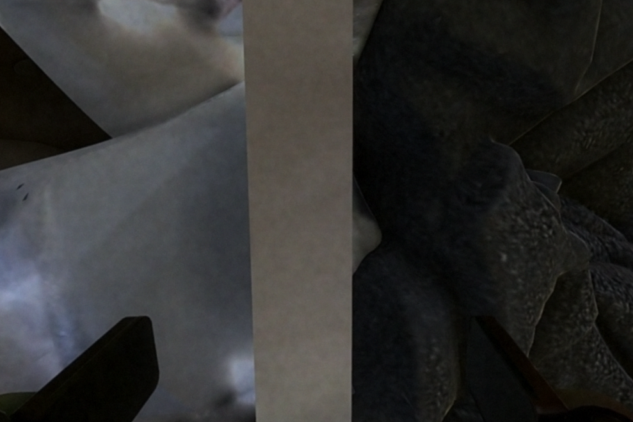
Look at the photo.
- For a straight-on approach to the point at 76,86, what lateral and vertical repositioning does the gripper need first? Round it.
- Left 14 centimetres, then up 8 centimetres.
- how far should the hand go to the side and up or down to be in front of the point at 360,182
Round it.
- Right 2 centimetres, then up 2 centimetres.
- From the fingertips, how far forward (along the gripper axis) is the point at 360,182? Round it.
- 18 centimetres.
